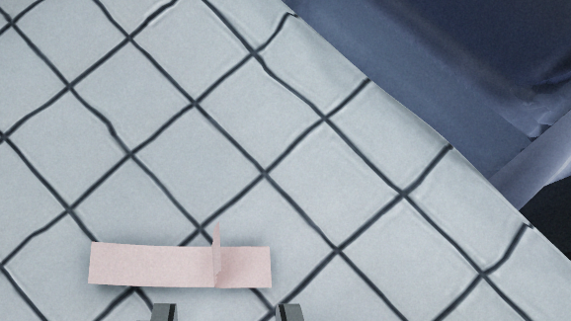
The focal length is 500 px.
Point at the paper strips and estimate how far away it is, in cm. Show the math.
Position in the image: (199, 266)
Edges: (150, 286), (152, 246)
Apparent span = √((152 - 150)² + (286 - 246)²) = 40 px
Physical span ≈ 1.7 cm
Distance = focal length · physical span / apparent span = 500 · 1.7 / 40 = 21.2 cm
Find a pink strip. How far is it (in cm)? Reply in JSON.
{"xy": [243, 266], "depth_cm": 20.9}
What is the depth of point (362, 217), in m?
0.217
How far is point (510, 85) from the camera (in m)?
0.371
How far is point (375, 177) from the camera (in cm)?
22.0
